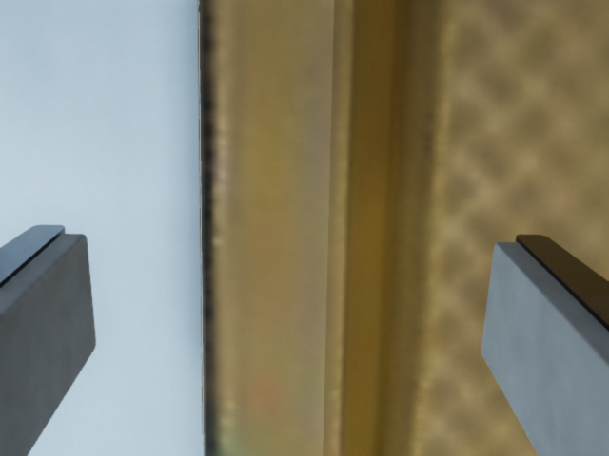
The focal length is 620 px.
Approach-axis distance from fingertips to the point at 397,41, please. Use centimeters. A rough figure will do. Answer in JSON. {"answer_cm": 5}
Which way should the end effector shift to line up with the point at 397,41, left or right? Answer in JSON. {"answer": "right"}
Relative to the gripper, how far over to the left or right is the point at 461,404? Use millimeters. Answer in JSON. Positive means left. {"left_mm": -38}
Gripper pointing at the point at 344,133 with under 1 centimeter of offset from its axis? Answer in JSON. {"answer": false}
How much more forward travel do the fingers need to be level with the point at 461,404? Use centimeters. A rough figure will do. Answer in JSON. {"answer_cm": 4}
